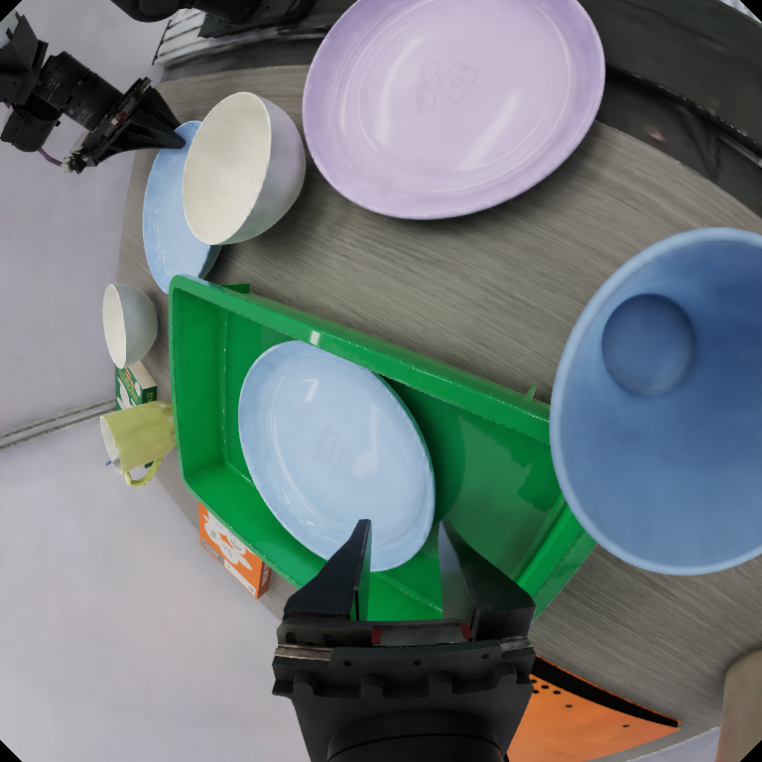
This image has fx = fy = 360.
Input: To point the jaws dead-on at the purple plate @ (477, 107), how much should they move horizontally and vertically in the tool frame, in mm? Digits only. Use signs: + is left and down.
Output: -47, -250
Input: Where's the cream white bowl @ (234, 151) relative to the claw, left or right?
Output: left
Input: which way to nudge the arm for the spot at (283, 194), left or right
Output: left
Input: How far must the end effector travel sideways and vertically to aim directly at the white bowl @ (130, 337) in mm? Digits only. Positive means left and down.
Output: 332, -128
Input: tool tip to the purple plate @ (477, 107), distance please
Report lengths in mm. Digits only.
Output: 254
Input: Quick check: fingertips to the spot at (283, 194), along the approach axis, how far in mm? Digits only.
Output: 48
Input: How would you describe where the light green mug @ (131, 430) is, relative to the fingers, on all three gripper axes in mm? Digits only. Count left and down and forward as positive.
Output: 329, -10, 205
